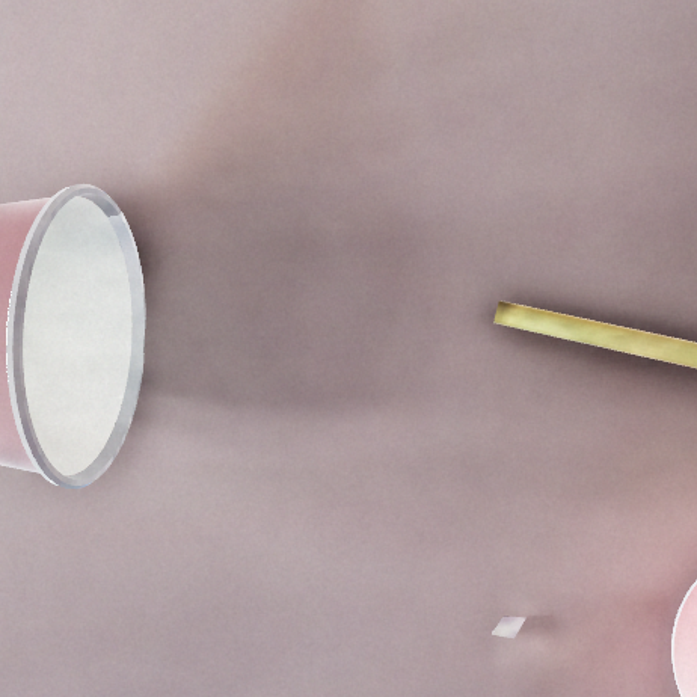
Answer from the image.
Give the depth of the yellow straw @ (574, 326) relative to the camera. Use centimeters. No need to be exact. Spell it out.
twenty-one centimetres
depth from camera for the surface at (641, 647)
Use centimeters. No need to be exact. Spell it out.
twenty-two centimetres
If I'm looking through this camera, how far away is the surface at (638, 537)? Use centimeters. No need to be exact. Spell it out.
twenty-two centimetres
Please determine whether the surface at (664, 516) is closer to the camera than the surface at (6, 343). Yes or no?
no
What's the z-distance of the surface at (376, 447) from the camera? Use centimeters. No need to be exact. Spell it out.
twenty-two centimetres
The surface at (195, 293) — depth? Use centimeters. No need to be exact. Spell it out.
twenty-two centimetres
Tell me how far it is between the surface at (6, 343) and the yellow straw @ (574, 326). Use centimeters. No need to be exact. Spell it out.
fourteen centimetres
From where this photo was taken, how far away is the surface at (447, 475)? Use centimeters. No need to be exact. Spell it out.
twenty-two centimetres
